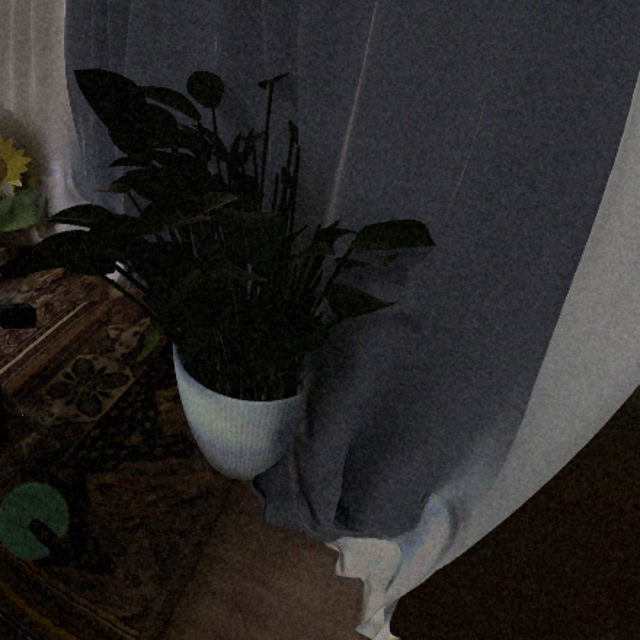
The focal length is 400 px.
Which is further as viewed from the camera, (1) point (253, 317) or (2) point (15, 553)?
(2) point (15, 553)

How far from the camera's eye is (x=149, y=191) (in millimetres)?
299

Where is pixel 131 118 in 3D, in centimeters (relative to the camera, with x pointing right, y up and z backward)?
(-9.6, 10.9, -17.6)

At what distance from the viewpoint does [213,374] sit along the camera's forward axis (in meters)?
0.29

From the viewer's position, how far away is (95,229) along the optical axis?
0.21m

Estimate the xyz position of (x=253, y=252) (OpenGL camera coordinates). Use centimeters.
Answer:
(-2.5, 2.6, -15.1)

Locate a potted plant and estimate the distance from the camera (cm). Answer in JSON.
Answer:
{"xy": [256, 413], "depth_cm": 30.0}

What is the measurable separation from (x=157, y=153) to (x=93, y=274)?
0.09 metres

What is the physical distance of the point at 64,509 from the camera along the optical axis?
30.1 cm

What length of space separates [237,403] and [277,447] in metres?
0.08

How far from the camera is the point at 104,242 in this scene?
19.5 cm

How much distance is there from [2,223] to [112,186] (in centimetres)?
35.9

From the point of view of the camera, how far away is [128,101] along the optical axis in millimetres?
169

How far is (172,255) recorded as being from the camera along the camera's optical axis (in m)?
0.22

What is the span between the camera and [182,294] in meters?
0.20

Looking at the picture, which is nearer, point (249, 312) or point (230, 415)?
point (249, 312)

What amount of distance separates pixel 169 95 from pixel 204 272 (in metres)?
0.15

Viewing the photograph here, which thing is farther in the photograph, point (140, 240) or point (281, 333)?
point (140, 240)
